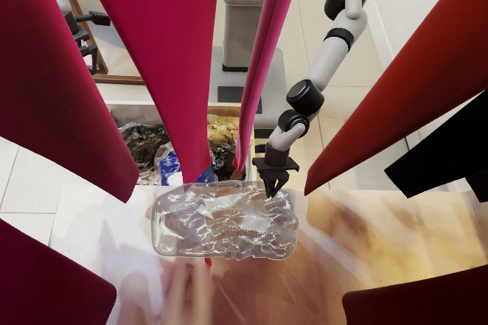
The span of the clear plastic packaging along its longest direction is 37cm.
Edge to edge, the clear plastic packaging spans 19cm.
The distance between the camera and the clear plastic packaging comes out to 67cm.
